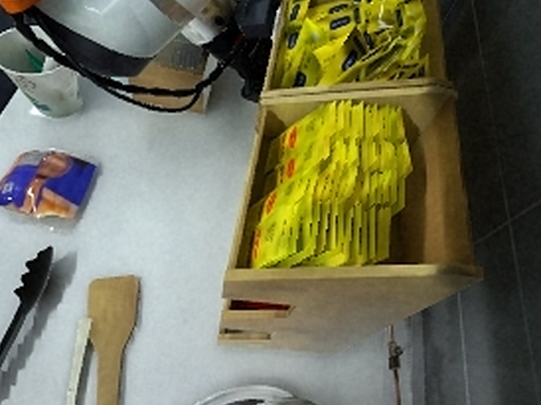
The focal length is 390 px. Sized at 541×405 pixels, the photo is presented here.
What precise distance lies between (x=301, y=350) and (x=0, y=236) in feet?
1.36

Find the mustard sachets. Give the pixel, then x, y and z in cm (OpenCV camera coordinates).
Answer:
(370, 161), at (8.4, -3.4, 29.8)

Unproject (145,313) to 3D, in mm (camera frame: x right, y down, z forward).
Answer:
(-142, 140, 581)

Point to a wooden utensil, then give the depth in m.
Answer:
(105, 313), 0.573 m

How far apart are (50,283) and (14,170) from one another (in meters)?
0.16

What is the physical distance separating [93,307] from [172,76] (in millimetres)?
341

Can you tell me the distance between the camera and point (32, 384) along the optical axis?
543 mm

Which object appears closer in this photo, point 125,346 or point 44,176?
point 125,346

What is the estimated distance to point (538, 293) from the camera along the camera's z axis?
0.923 feet

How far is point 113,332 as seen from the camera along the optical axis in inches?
22.19

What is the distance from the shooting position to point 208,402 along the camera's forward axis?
518 millimetres

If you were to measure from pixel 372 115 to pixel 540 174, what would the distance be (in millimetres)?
160

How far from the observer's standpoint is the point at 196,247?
0.62 m

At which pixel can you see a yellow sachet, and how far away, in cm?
(310, 131), 32.9 cm

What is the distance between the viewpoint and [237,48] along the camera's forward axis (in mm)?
547

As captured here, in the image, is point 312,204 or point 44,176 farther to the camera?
point 44,176

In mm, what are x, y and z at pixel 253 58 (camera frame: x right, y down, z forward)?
(-10, -231, 633)

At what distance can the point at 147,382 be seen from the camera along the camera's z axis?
0.55m

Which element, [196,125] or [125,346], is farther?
[196,125]

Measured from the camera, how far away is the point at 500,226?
0.34m
